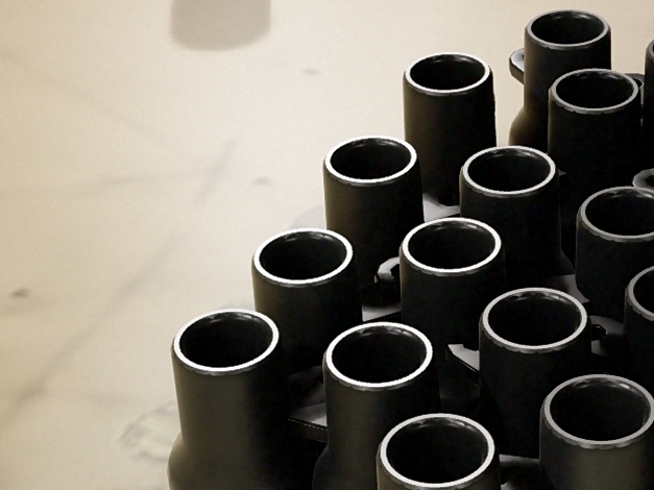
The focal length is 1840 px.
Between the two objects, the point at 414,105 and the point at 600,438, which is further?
the point at 414,105

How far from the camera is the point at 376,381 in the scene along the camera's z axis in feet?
1.011

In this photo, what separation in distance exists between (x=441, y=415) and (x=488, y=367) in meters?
0.022

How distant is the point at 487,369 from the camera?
30.2 cm

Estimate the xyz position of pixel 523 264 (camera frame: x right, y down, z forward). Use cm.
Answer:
(3.7, 0.4, 34.2)

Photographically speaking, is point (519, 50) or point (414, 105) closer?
point (414, 105)

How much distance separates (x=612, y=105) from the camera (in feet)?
1.220

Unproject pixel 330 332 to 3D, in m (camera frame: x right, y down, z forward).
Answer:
(0.001, 0.015, 0.321)

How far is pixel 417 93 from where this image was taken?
1.213 ft

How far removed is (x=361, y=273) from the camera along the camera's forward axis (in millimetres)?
351

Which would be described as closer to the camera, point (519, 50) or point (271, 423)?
point (271, 423)

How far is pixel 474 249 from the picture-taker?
329mm

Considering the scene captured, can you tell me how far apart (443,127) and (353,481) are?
96mm

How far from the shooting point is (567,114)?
35.9cm

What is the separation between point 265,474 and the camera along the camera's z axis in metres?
0.307

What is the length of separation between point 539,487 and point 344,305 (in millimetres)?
52

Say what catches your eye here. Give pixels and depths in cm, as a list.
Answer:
- black stepped cylinder [610, 469]: 27.5 cm

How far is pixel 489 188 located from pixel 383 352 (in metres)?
0.058
